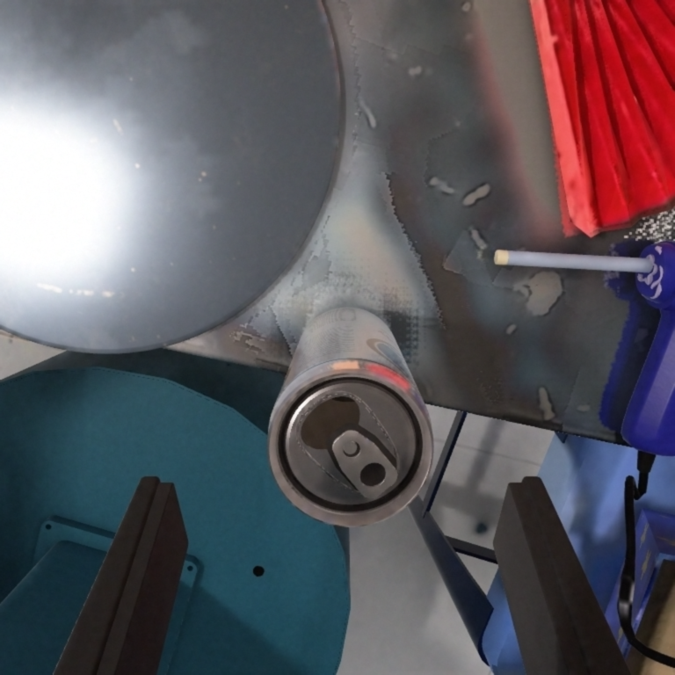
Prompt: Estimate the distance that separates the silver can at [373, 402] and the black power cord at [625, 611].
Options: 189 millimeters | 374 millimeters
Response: 189 millimeters

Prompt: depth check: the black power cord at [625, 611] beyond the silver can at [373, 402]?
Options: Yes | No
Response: Yes

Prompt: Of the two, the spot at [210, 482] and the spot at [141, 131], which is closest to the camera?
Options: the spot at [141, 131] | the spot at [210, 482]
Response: the spot at [141, 131]

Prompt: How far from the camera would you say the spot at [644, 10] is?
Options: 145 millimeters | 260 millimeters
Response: 260 millimeters

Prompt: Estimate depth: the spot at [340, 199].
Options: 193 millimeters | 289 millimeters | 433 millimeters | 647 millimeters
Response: 289 millimeters

